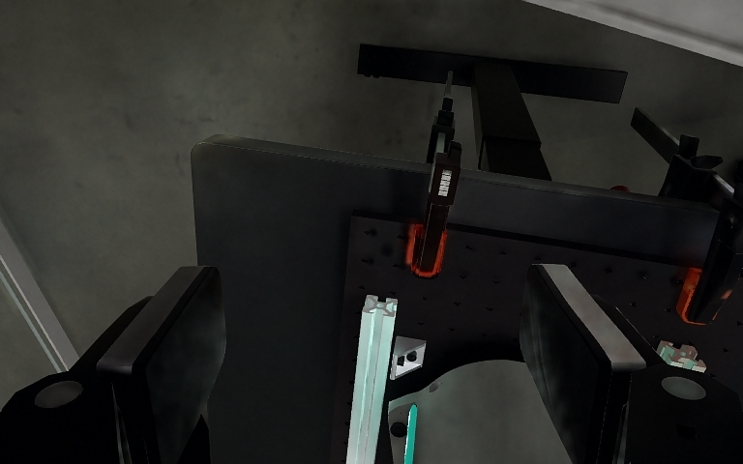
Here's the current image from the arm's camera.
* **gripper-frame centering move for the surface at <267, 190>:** 0.083 m left, 0.063 m down
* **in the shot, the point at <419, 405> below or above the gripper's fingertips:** below
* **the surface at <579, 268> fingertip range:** 0.318 m
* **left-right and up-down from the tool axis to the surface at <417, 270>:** 0.034 m right, 0.113 m down
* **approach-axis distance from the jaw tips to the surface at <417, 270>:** 0.260 m
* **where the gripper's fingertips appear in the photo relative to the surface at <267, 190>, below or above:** below
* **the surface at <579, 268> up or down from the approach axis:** down
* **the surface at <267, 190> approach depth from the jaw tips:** 0.302 m
